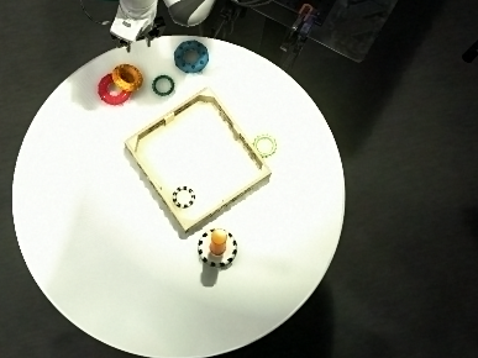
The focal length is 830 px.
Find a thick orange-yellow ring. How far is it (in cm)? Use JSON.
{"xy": [120, 69], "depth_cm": 231.2}
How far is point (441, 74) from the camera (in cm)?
340.9
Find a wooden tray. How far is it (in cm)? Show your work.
Position in the image: (210, 149)
Endpoints: (166, 112), (229, 204)
Size in pixels = √((229 - 166)² + (204 - 112)²) = 112 px
Real size ≈ 30.5 cm
Depth = focal length × real size / size in pixels = 830 × 30.5 / 112 = 226.0 cm
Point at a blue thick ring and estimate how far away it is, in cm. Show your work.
Position in the image: (203, 52)
Endpoints: (179, 44), (203, 69)
Size in pixels = √((203 - 179)² + (69 - 44)²) = 35 px
Real size ≈ 9.8 cm
Depth = focal length × real size / size in pixels = 830 × 9.8 / 35 = 232.4 cm
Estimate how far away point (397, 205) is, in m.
3.310
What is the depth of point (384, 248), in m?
3.278
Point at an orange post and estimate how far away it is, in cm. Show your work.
Position in the image: (218, 249)
Endpoints: (197, 248), (237, 248)
Size in pixels = 237 - 197 = 40 px
Real size ≈ 10.4 cm
Depth = focal length × real size / size in pixels = 830 × 10.4 / 40 = 215.8 cm
